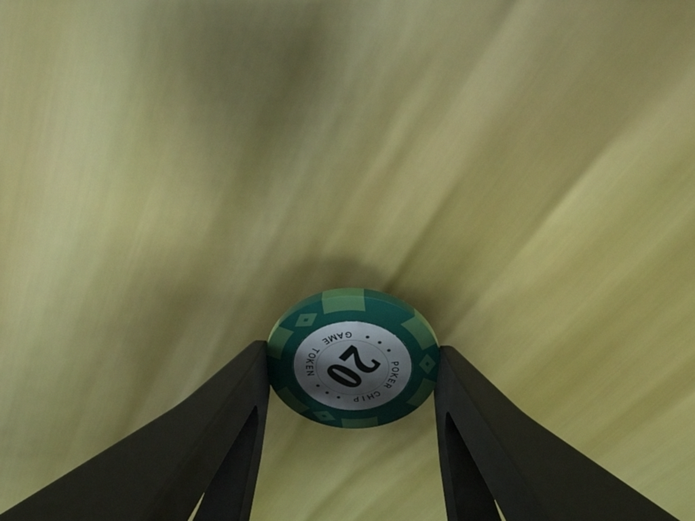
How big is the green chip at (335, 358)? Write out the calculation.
True span ≈ 3.9 cm
Edges: (266, 358), (440, 358)
Apparent span = 440 - 266 = 174 px
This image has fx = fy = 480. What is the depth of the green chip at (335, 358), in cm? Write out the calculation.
Depth = focal length * true span / apparent span = 480 * 3.9 / 174 = 10.8 cm
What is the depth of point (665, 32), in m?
0.101
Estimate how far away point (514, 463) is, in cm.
6.3
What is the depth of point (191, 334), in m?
0.146
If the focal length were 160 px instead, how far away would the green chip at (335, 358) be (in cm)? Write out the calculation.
Depth = focal length * true span / apparent span = 160 * 3.9 / 174 = 3.6 cm
